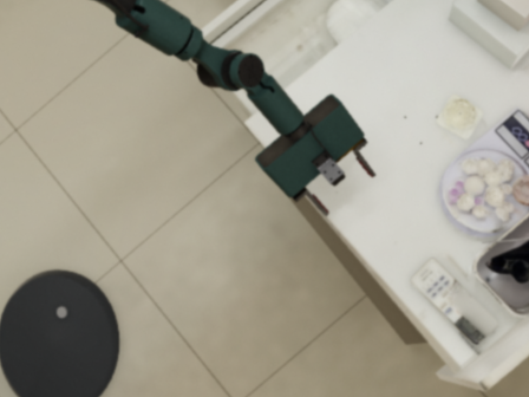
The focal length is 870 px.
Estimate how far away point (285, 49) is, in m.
1.711
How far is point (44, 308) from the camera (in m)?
2.281
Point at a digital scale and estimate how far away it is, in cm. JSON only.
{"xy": [515, 135], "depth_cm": 146.8}
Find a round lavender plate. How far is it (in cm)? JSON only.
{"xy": [449, 182], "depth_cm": 145.8}
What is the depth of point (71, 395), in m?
2.265
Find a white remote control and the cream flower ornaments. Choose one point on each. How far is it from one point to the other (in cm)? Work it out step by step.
White remote control: pixel (461, 316), depth ≈ 143.1 cm
Cream flower ornaments: pixel (490, 176), depth ≈ 143.3 cm
Offset across the image ≈ 23.5 cm
Depth offset = 143.3 − 143.1 = 0.2 cm
Distance = √(offset across the image² + depth offset²) = √(23.5² + 0.2²) = 23.5 cm
